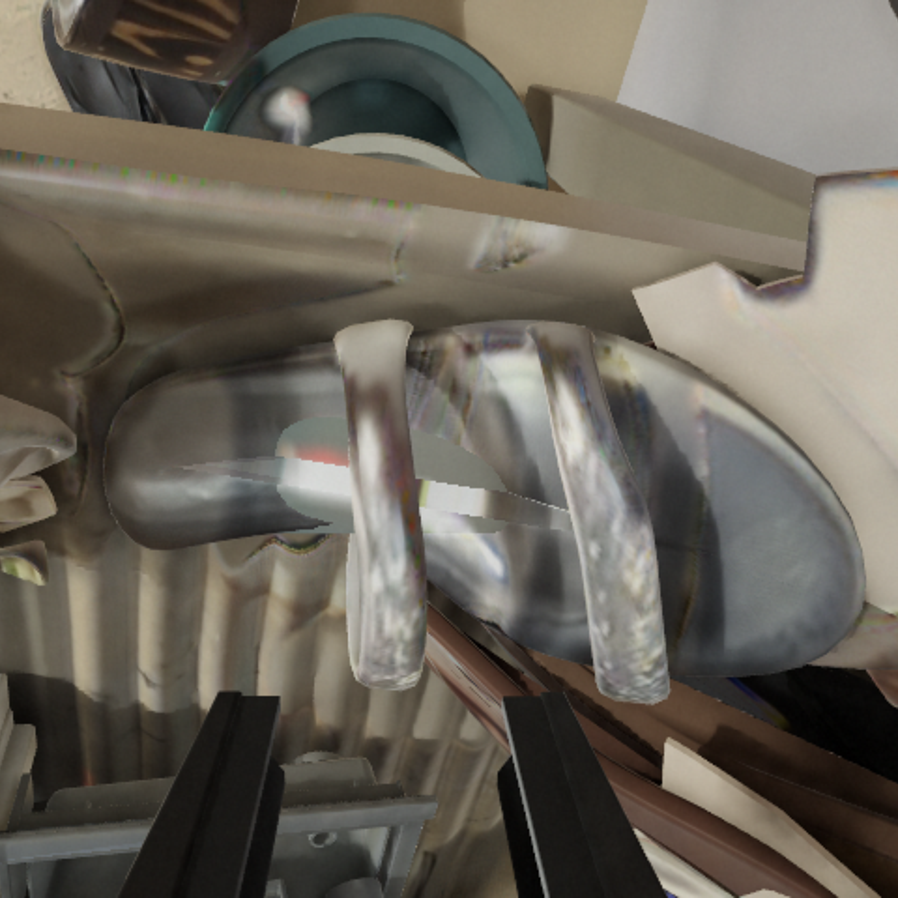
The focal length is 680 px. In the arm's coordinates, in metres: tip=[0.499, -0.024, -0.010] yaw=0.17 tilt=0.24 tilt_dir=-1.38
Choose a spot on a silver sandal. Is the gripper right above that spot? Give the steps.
Silver sandal: at (457, 448)
Going straight down, the gripper lands at: (390, 619)
Error right in the picture ≈ 0.019 m
Error up in the picture ≈ 0.018 m
Picture right, in the arm's axes = (cos(yaw), sin(yaw)) = (cos(0.17), sin(0.17)) = (0.986, 0.169)
Picture up, in the arm's axes = (-sin(yaw), cos(yaw)) = (-0.169, 0.986)
Move = error right · picture right + error up · picture up = 0.019 · (0.986, 0.169) + 0.018 · (-0.169, 0.986) = (0.016, 0.021) m
Goal = tip + move = (0.499, -0.024) + (0.016, 0.021) = (0.515, -0.003) m
Length of the move = √(0.016² + 0.021²) = 0.026 m
Lined up (within 0.02 m)? 0.026 ≥ 0.02, so no
